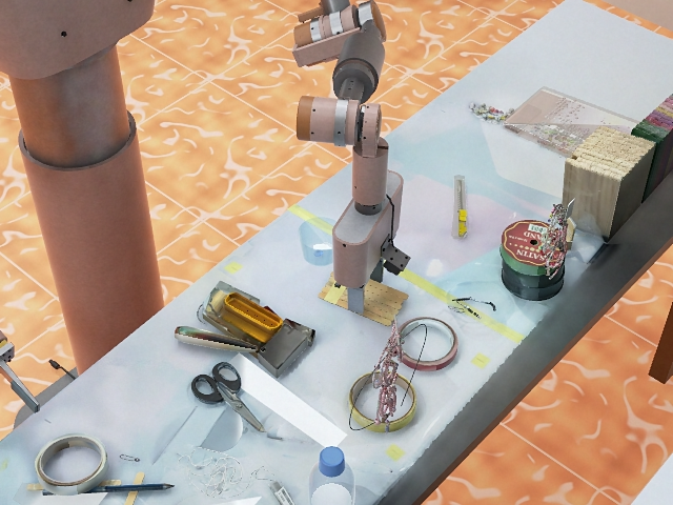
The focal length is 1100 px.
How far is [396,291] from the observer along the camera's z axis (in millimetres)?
1523

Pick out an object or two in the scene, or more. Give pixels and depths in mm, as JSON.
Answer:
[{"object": "black handled scissors", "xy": [220, 382], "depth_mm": 1415}, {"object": "long flat strip", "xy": [273, 401], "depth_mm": 1403}, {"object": "tape roll", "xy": [73, 487], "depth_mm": 1285}]

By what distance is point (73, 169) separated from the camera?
5.281ft

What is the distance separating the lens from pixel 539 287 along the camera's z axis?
1513 mm

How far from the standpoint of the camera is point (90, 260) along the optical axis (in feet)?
5.713

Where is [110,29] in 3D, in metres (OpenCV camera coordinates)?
(-0.301, -0.297, 1.470)

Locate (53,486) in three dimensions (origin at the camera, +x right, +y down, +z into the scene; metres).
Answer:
(-0.331, 0.273, 1.287)

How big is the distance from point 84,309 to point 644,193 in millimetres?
917

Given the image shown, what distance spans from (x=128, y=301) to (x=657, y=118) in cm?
89.0

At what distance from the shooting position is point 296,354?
1446 mm

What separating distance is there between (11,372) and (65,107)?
1.398 feet

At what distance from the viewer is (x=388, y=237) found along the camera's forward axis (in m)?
1.436

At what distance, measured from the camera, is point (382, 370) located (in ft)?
3.727

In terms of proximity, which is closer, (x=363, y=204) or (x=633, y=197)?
(x=363, y=204)

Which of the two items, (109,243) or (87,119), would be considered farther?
(109,243)

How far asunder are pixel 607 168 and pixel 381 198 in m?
0.375

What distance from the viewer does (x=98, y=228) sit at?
1.697 meters

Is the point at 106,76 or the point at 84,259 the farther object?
the point at 84,259
